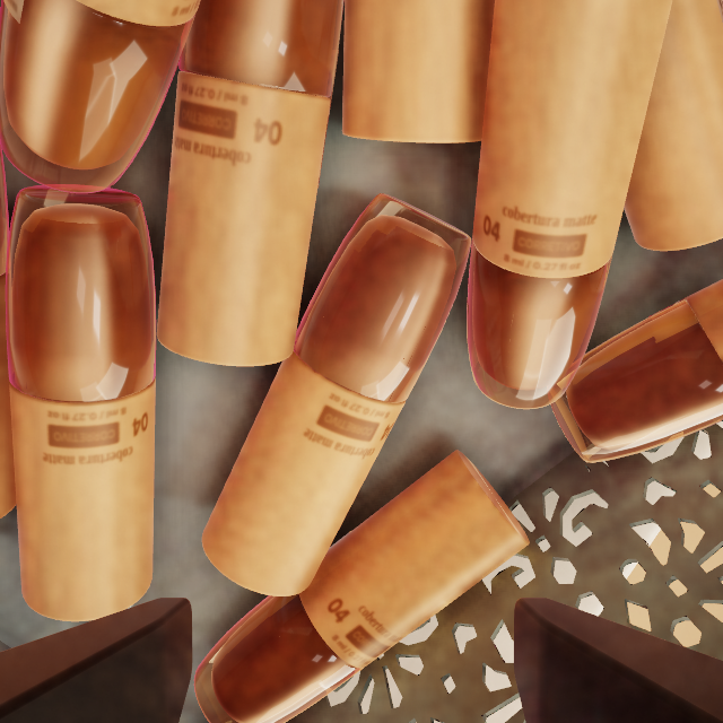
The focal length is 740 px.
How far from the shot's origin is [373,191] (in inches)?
6.26

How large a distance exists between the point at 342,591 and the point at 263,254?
0.267ft

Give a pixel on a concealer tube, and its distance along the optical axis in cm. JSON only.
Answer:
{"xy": [364, 301], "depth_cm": 14.1}

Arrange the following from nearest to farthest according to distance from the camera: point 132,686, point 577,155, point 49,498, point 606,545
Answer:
point 132,686 → point 577,155 → point 49,498 → point 606,545

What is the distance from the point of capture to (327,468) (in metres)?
0.15

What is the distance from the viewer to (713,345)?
0.15 metres

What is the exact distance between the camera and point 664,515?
0.16 metres

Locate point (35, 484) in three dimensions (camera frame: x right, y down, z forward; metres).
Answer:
(-0.063, 0.024, 0.143)

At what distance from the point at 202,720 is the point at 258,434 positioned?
0.10 m

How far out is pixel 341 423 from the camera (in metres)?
0.15

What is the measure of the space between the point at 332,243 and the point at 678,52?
76mm

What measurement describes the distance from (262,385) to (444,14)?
8.8cm

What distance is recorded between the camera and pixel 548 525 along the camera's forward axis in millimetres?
178

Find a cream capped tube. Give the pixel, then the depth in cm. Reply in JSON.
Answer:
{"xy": [275, 670], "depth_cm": 17.0}

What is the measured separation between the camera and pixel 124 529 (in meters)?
0.15

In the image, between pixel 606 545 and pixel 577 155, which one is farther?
pixel 606 545

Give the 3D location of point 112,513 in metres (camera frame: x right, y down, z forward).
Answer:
(-0.050, 0.030, 0.148)

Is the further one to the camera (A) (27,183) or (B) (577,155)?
(A) (27,183)

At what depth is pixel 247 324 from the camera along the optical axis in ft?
0.45
